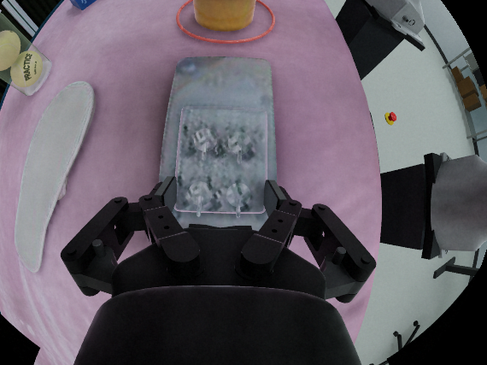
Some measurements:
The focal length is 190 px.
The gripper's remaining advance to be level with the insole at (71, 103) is 52 millimetres.
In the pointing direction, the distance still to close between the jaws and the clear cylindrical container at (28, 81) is 62 millimetres.
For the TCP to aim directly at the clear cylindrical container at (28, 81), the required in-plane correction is 309 millimetres left and 144 millimetres up.
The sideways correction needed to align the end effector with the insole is 188 millimetres left.
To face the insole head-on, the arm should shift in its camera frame up.
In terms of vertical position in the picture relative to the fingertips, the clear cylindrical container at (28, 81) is further up.
